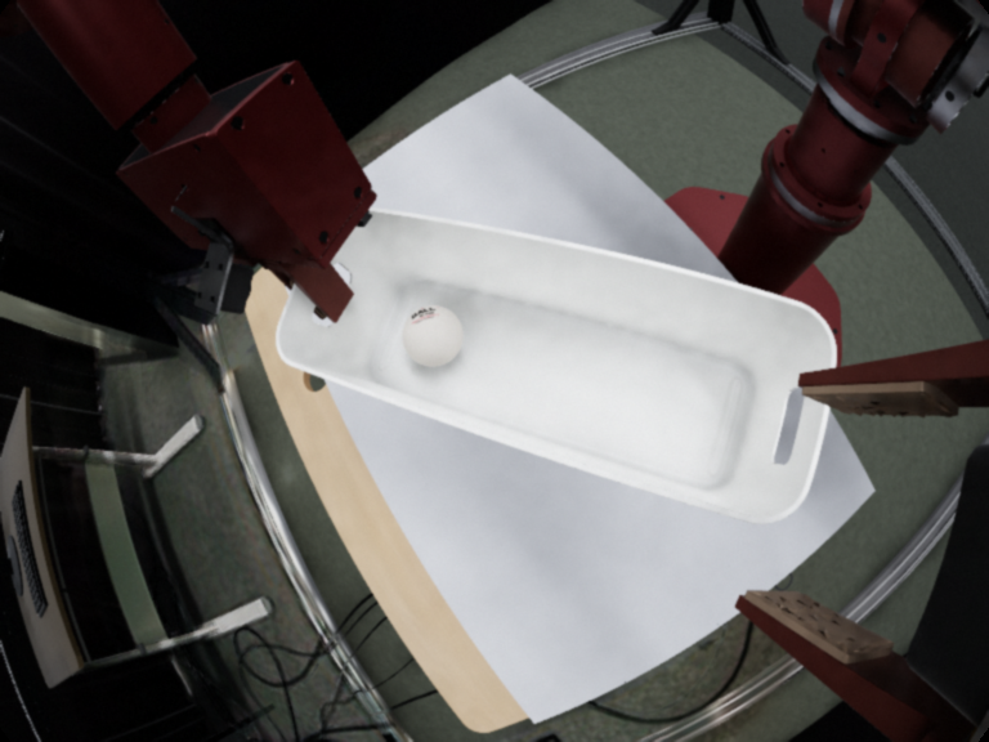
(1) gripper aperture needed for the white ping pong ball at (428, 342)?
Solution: Somewhere near 3.9 cm.
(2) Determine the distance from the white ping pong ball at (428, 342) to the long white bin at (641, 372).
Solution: Around 13.4 cm.
